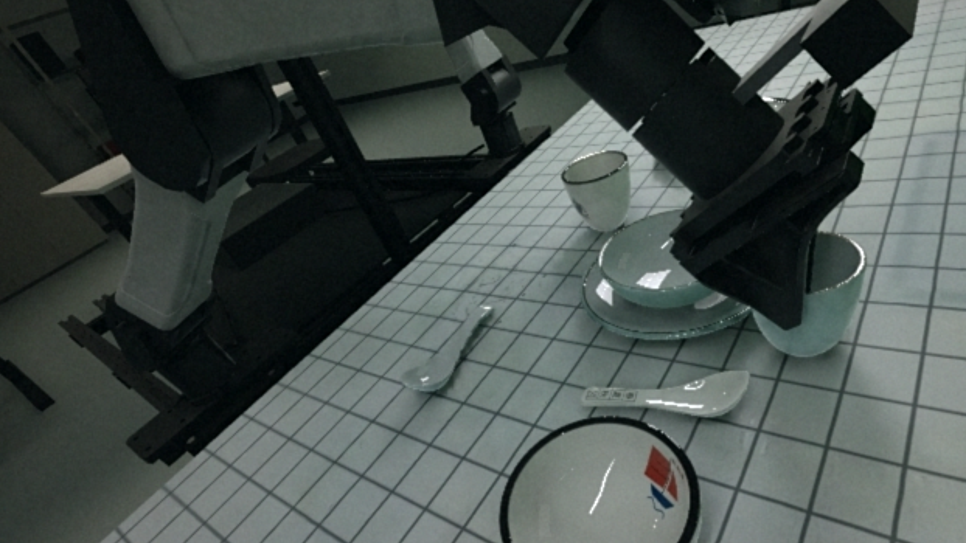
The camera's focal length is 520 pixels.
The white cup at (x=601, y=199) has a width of 71 mm.
